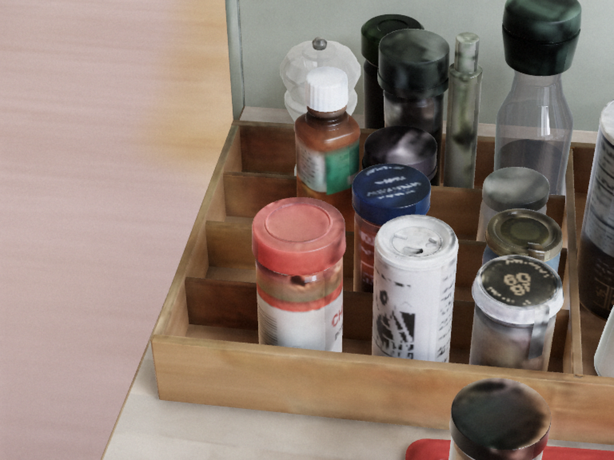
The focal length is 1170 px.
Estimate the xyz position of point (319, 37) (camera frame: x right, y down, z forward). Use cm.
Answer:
(0.9, -13.7, 83.7)

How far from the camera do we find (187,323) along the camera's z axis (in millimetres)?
799

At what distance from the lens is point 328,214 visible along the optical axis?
2.321ft

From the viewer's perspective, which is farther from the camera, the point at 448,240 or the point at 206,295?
the point at 206,295

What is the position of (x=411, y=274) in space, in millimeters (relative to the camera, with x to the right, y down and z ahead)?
(61, 26, 683)

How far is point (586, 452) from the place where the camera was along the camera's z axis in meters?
0.71

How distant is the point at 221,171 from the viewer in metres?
0.88

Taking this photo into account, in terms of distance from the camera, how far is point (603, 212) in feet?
2.48

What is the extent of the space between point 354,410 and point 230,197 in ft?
0.74

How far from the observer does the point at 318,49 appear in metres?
0.84

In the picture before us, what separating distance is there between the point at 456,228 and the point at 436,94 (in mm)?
106

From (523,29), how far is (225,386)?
1.009 feet

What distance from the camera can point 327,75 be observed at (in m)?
0.78

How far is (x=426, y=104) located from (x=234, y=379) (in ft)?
0.82

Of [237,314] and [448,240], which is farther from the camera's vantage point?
[237,314]

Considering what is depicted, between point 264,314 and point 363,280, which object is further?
point 363,280

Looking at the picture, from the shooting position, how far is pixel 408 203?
73.2cm
